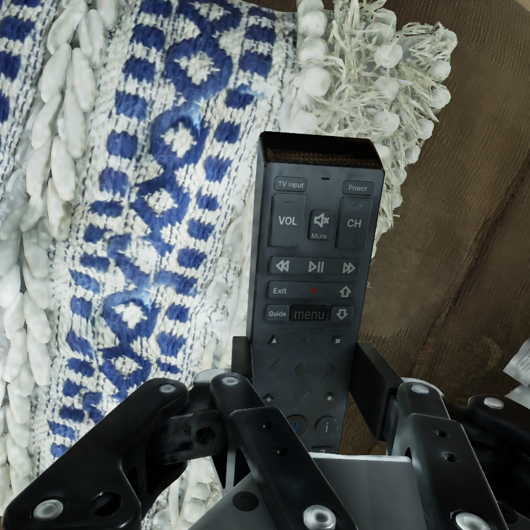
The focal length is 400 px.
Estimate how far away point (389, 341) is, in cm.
40.7
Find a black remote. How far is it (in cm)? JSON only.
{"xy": [333, 232], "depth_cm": 14.7}
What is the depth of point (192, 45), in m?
0.237
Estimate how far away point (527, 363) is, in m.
0.335
